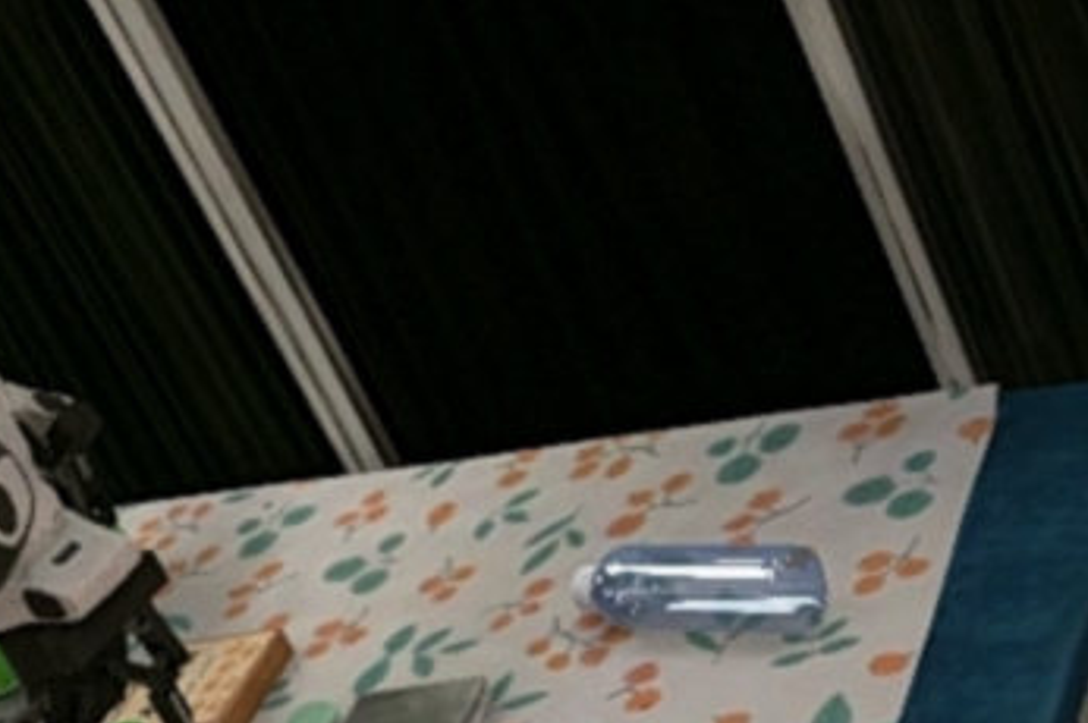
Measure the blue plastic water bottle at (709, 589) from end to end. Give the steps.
True span ≈ 15.9 cm
Opposite edges: (591, 589), (827, 589)
Span in the image = 827 − 591 = 236 px
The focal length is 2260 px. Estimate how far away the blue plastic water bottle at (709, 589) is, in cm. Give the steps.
Distance from the camera = focal length × true span / span in the image = 2260 × 15.9 / 236 = 152.3 cm
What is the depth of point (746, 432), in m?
1.670
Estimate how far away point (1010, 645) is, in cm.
132.4
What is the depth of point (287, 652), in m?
1.650
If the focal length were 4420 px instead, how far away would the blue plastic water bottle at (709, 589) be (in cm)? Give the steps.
Distance from the camera = focal length × true span / span in the image = 4420 × 15.9 / 236 = 297.8 cm
